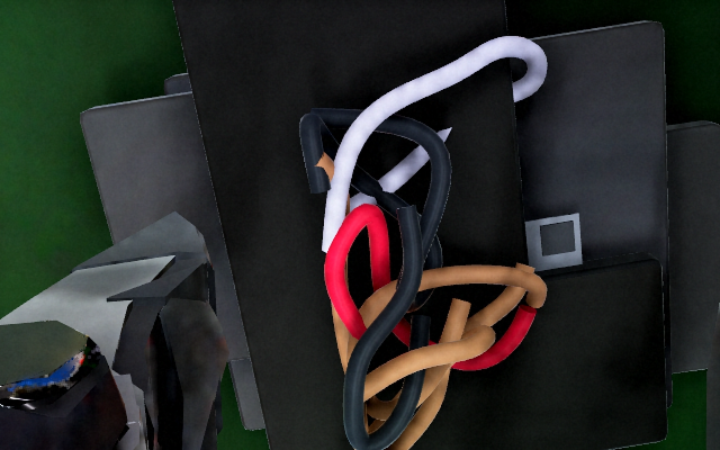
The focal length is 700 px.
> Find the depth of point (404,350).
10.3 centimeters.
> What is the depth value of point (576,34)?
9.6 centimeters.
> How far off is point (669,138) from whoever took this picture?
10.7 centimeters.
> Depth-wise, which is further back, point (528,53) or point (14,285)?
Point (14,285).
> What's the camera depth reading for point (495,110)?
9.4 centimeters.
